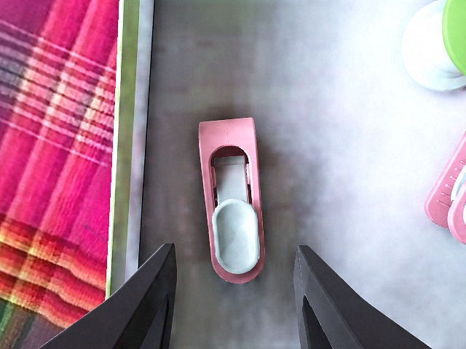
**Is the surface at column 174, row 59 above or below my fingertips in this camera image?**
The surface at column 174, row 59 appears above the fingertips in the camera image.

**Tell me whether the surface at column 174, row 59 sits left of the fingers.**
yes

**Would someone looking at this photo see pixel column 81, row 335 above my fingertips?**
No.

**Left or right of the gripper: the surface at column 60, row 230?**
My answer: left.

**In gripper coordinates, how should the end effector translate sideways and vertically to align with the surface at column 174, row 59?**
Move the gripper 22 mm to the left and 50 mm up.

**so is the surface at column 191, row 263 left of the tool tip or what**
yes

